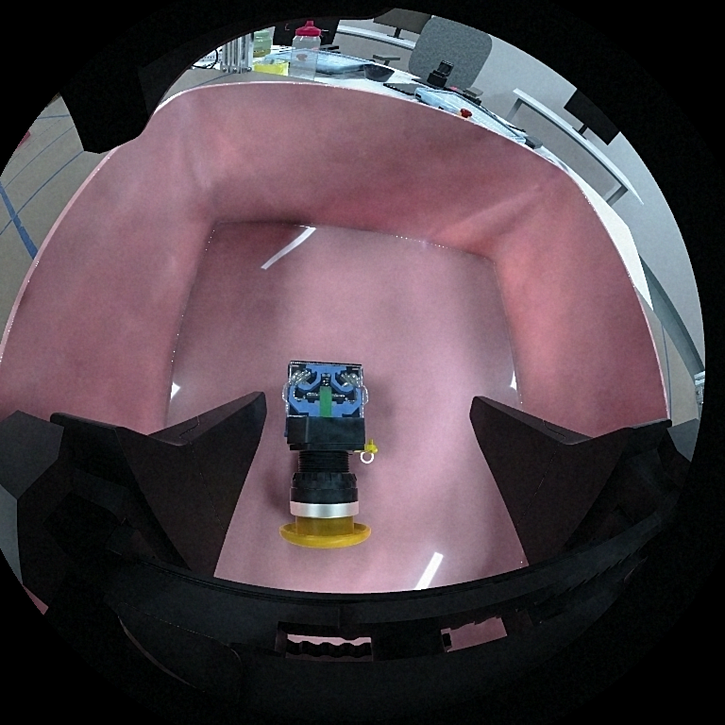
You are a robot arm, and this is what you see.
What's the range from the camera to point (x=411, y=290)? Around 17.4 cm
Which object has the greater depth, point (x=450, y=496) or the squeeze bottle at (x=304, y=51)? The squeeze bottle at (x=304, y=51)
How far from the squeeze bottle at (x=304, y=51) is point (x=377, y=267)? Around 65.8 cm
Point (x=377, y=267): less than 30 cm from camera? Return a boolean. True
